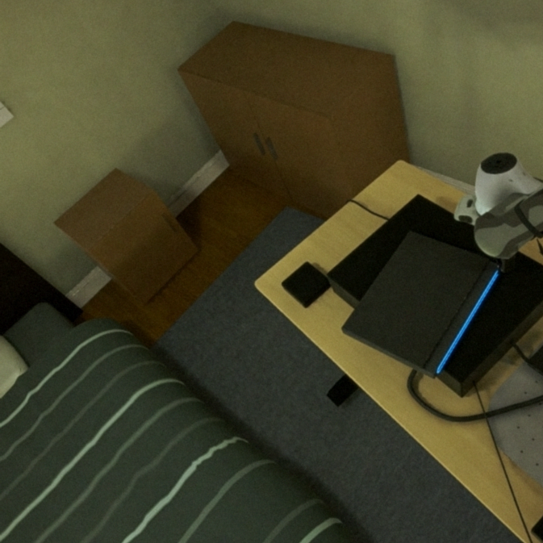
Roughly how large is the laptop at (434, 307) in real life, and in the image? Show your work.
Real size ≈ 26.3 cm
Opposite edges: (379, 273), (466, 326)
Apparent size = √((466 - 379)² + (326 - 273)²) = 102 px
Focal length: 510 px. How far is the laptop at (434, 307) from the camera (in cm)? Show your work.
Distance = focal length × real size / apparent size = 510 × 26.3 / 102 = 131.5 cm
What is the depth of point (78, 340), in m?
2.417
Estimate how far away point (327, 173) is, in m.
2.503
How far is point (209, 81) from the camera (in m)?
2.599
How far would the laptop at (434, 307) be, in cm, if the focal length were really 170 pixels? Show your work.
Distance = focal length × real size / apparent size = 170 × 26.3 / 102 = 43.8 cm
